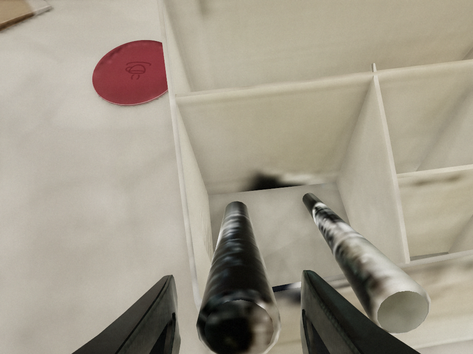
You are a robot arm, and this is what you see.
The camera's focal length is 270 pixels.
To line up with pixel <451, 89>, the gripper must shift right.
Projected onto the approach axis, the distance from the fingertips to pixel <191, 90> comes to 138 millimetres.
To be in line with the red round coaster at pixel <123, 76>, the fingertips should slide 112 millimetres to the left.
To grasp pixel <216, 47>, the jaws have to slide left.
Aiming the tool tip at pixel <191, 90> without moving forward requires 32 millimetres to the left and 55 millimetres up.
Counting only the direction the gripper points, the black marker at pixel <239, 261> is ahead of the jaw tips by 13 millimetres.
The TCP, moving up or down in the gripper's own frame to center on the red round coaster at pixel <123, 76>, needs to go 61 millimetres up.
